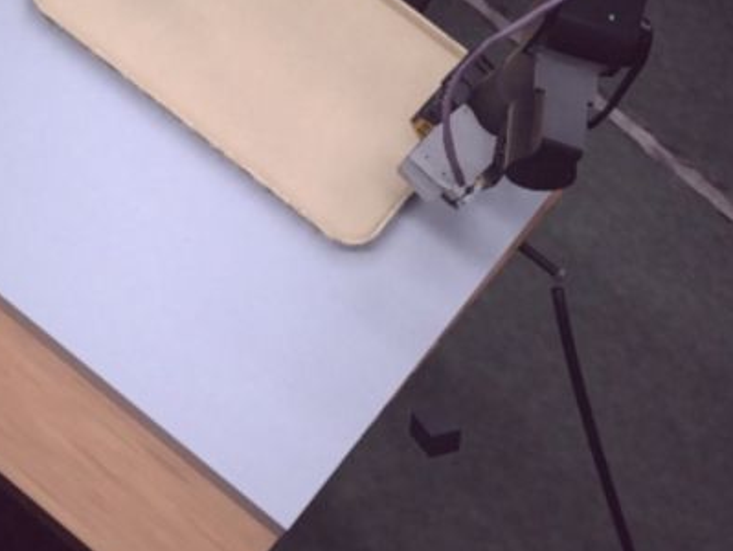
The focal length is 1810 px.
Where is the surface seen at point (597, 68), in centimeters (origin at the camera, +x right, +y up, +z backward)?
(18.2, 16.3, -141.9)

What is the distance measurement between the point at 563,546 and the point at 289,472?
953 mm

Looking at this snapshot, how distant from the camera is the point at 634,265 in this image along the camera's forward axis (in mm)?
2579

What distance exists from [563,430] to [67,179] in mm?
1077

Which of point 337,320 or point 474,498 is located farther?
point 474,498

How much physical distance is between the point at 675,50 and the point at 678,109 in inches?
4.42

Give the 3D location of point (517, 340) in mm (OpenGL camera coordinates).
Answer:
(204, -88, -2449)

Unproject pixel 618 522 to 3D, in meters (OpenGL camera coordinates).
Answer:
(0.263, -0.258, -1.893)

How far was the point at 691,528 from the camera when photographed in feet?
7.874

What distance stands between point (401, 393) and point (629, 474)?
0.329 m

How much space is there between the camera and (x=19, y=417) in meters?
1.410

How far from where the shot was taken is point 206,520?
1421 mm

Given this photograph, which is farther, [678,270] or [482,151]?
[678,270]

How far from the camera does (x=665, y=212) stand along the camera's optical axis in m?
2.646

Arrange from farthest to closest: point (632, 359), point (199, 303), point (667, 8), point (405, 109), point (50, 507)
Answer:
point (667, 8) > point (632, 359) > point (405, 109) > point (199, 303) > point (50, 507)

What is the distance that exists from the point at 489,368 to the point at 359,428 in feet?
3.108

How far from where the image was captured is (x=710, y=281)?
2.611 metres

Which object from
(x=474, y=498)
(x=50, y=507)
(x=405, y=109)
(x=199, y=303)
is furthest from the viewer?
(x=474, y=498)

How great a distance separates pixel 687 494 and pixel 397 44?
98.3cm

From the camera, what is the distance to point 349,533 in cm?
222.9

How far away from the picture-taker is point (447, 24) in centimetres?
267.7

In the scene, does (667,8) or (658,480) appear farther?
(667,8)

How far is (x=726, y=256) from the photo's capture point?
2.644 m
